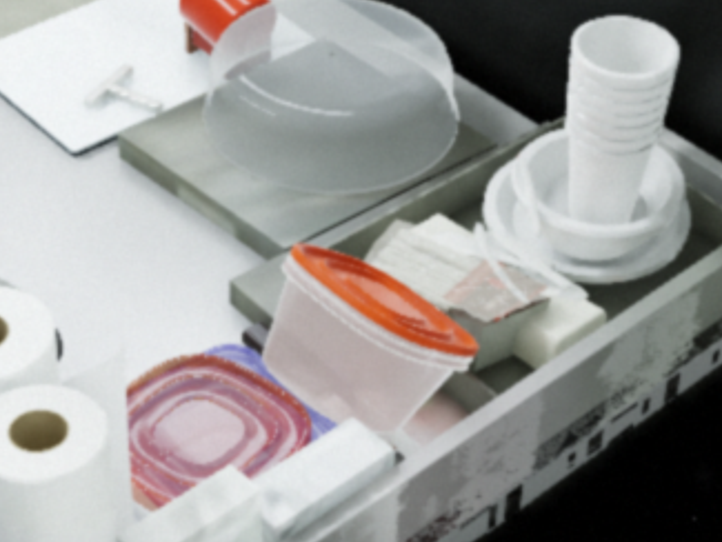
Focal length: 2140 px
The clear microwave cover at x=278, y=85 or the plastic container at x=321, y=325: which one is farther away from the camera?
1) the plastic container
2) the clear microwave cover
2
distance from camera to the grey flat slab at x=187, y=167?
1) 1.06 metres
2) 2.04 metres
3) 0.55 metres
2
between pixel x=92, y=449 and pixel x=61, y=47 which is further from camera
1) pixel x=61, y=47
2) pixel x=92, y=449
1
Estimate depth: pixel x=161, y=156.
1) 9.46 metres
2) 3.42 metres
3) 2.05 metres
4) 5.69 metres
3
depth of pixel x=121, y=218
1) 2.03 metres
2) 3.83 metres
1
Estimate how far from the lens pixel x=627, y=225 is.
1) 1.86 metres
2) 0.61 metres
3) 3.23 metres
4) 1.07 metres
1
